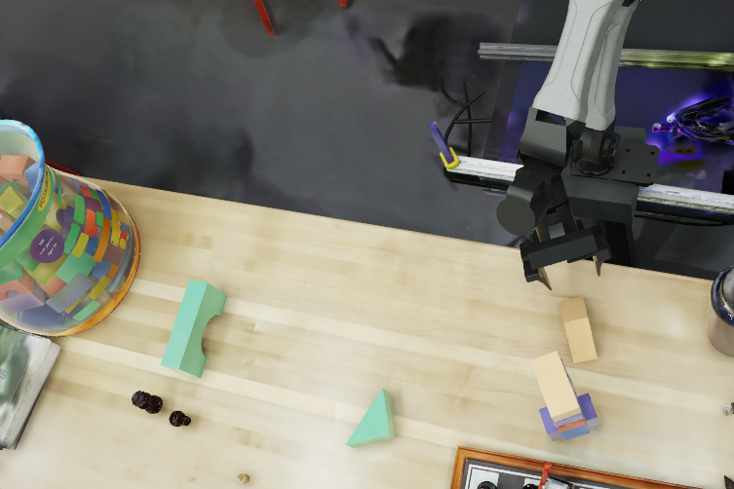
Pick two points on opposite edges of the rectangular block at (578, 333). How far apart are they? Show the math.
Real span ~ 10.0 cm
Endpoints: (570, 299), (585, 361)
Span in the image = sqrt((585 - 570)**2 + (361 - 299)**2) = 64 px
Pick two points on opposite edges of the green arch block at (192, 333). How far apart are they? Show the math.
Real span ~ 15.4 cm
Endpoints: (180, 372), (209, 284)
Span in the image = sqrt((209 - 180)**2 + (372 - 284)**2) = 93 px
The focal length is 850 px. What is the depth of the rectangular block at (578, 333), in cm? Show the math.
Depth = focal length * real span / span in the image = 850 * 10.0 / 64 = 132.8 cm
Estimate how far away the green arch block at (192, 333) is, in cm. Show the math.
Depth = focal length * real span / span in the image = 850 * 15.4 / 93 = 140.8 cm
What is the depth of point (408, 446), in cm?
132.8
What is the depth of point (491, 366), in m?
1.342
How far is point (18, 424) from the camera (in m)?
1.499
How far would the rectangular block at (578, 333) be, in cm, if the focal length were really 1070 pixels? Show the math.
Depth = focal length * real span / span in the image = 1070 * 10.0 / 64 = 167.2 cm
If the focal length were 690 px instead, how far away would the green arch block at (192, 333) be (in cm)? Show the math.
Depth = focal length * real span / span in the image = 690 * 15.4 / 93 = 114.3 cm
